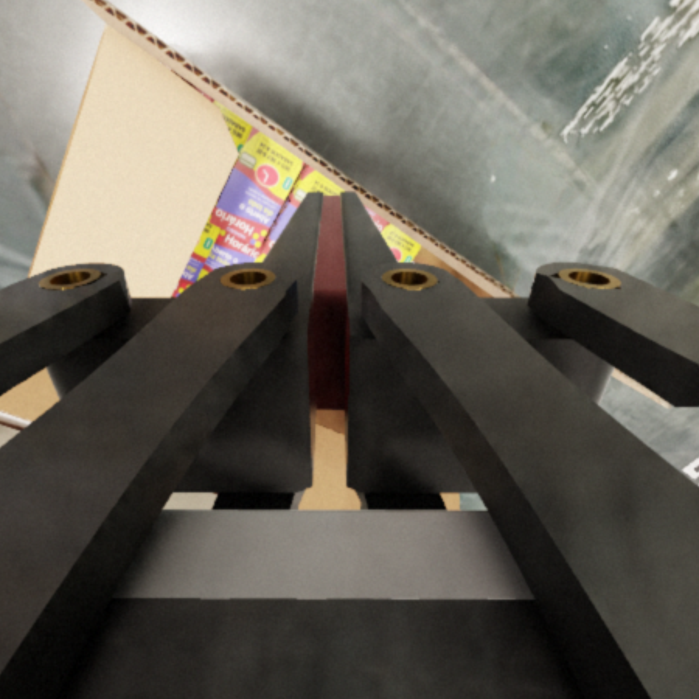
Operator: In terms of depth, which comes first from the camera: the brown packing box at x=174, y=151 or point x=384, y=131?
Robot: The brown packing box at x=174, y=151
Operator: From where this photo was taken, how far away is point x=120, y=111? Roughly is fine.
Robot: Roughly 23cm
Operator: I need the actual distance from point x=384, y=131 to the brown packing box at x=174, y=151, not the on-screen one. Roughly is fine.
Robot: Roughly 22cm
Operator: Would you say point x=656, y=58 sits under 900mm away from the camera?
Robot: Yes
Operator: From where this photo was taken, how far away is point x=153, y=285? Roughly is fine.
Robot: Roughly 29cm
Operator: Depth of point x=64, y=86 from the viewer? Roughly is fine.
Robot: Roughly 33cm
